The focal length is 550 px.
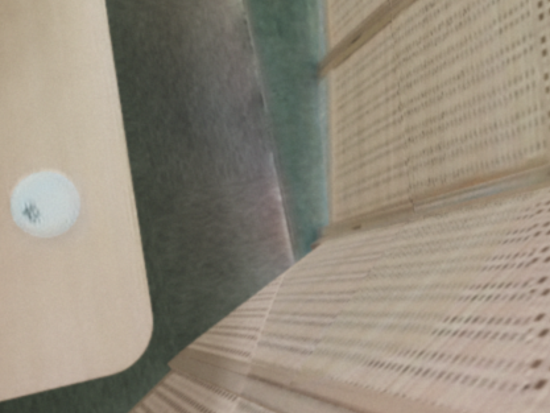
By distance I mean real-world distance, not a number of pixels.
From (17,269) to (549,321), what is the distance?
1.717ft

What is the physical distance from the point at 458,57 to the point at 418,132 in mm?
165

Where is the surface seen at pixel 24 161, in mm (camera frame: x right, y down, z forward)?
(-277, -49, 587)

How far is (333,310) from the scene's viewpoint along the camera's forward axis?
0.92m

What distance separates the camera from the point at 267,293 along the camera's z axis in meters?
1.30

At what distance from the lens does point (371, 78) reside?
1355 millimetres

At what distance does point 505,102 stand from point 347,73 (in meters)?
0.57

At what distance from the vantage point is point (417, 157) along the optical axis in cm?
116.0

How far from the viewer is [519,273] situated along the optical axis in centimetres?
65.4

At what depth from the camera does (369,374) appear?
0.65 metres

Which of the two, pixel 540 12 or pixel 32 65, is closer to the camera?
pixel 32 65

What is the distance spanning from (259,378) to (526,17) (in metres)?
0.72

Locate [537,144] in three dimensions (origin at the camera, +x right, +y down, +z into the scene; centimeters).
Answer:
(40.0, -9.6, 89.0)

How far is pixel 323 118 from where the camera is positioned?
157.9 centimetres

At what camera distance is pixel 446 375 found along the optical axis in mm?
554

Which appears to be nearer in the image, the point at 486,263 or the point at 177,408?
the point at 486,263
